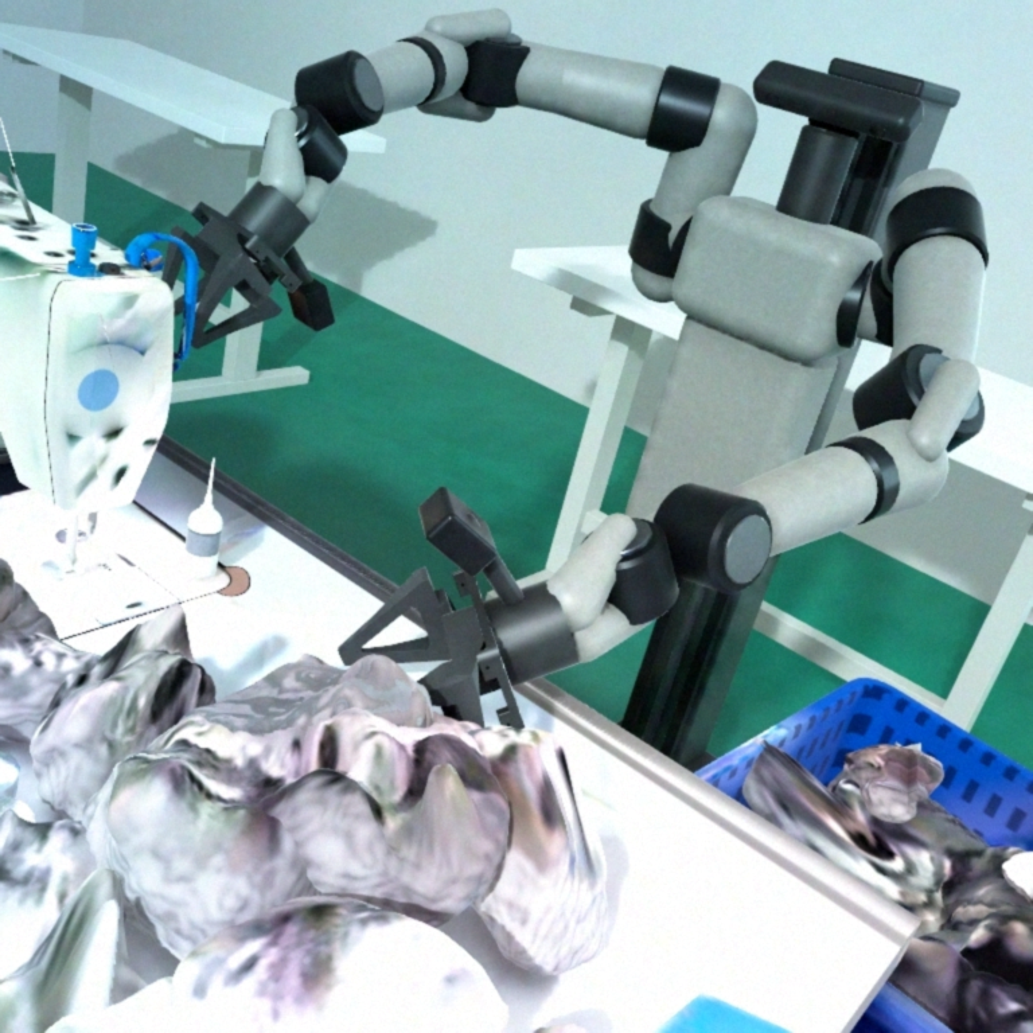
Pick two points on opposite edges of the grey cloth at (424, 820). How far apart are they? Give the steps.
Real size ~ 10.7 cm
Edges: (292, 782), (506, 845)
Apparent size = sqrt((506 - 292)**2 + (845 - 782)**2) = 223 px
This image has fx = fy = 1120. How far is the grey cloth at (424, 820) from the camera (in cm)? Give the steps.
Depth = focal length * real size / apparent size = 1120 * 10.7 / 223 = 53.7 cm
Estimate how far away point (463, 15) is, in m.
1.16
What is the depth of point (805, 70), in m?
1.16
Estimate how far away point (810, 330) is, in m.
1.16
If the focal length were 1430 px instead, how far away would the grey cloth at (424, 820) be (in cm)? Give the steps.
Depth = focal length * real size / apparent size = 1430 * 10.7 / 223 = 68.6 cm
